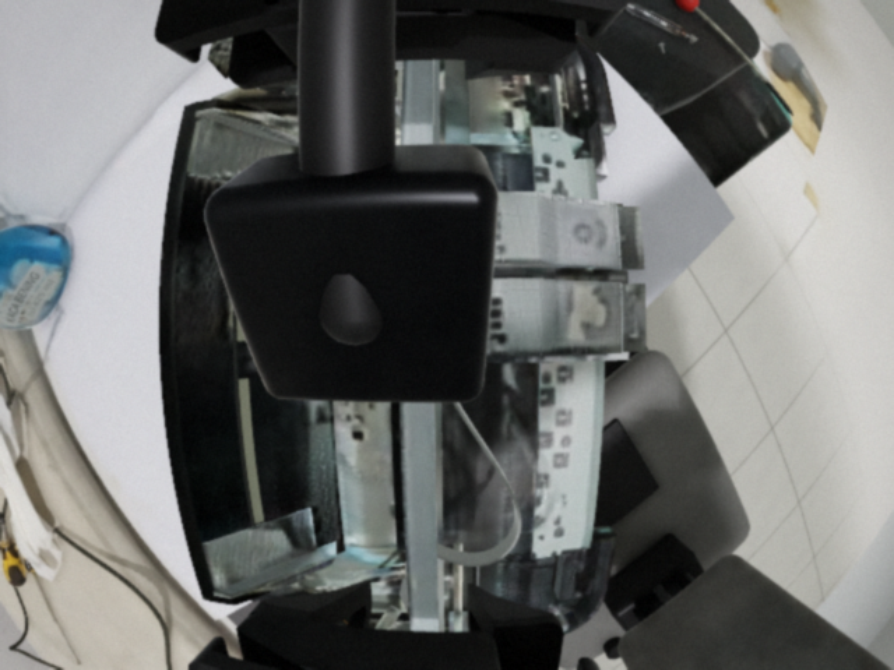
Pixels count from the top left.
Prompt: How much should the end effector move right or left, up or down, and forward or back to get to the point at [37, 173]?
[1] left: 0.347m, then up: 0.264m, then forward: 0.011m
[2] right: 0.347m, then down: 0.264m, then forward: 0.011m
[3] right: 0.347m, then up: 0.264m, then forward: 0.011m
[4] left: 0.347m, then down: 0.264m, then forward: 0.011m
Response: 1

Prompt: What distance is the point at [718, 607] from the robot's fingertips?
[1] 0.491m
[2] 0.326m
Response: 2

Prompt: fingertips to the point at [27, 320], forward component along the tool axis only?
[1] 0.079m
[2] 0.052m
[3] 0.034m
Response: 2

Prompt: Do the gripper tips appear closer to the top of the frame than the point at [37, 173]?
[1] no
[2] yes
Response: 1

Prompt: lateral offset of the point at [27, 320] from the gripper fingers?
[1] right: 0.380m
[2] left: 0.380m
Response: 2

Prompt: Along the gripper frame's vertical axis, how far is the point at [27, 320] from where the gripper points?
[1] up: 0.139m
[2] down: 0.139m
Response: 1

